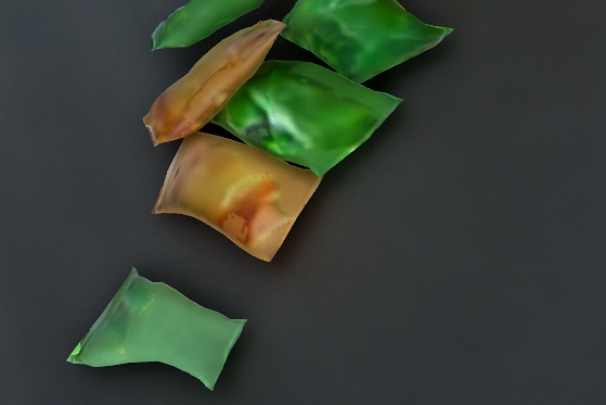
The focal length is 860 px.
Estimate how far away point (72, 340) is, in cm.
23.0
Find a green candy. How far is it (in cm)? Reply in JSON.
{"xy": [311, 134], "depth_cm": 21.6}
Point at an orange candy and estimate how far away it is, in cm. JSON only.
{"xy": [246, 212], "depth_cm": 21.1}
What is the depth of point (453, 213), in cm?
19.6
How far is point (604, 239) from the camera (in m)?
0.176
